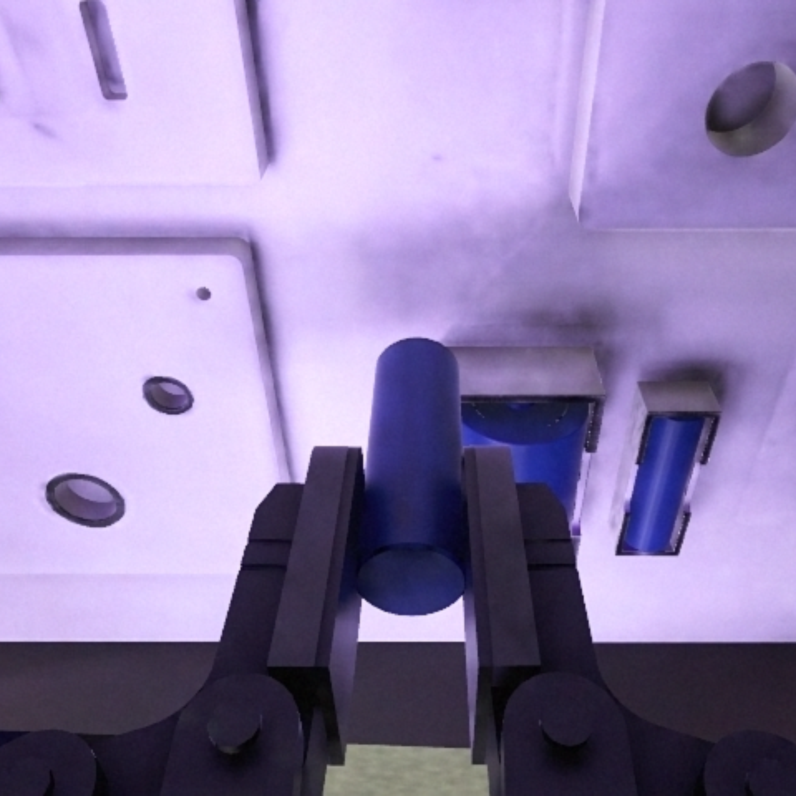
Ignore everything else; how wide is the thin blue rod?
0.013 meters
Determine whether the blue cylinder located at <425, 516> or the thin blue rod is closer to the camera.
the blue cylinder
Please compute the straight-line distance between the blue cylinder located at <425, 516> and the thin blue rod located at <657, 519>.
0.123 meters
